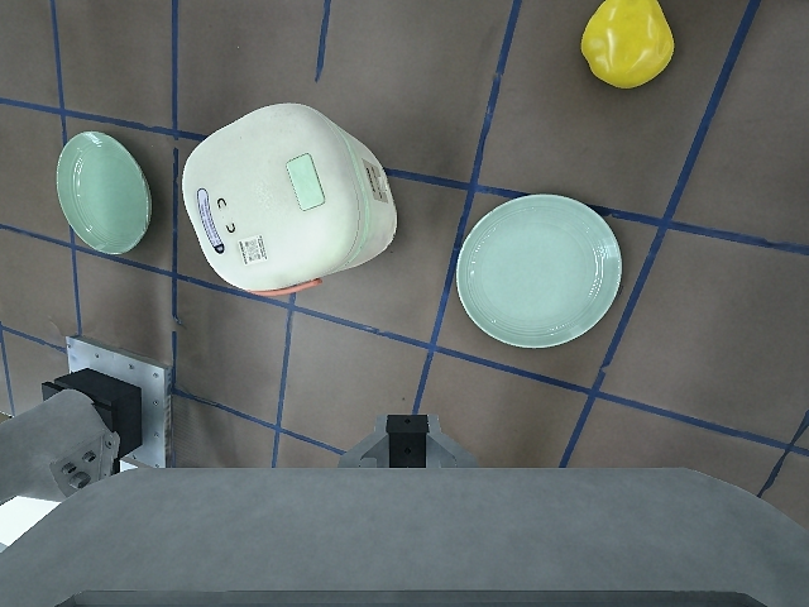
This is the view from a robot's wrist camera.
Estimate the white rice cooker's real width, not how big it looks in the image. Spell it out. Two hundred five millimetres.
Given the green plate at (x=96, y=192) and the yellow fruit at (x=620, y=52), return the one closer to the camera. The yellow fruit.
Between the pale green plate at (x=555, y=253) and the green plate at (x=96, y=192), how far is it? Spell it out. Seven hundred seventy-five millimetres.
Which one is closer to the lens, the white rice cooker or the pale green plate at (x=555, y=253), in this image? The white rice cooker.
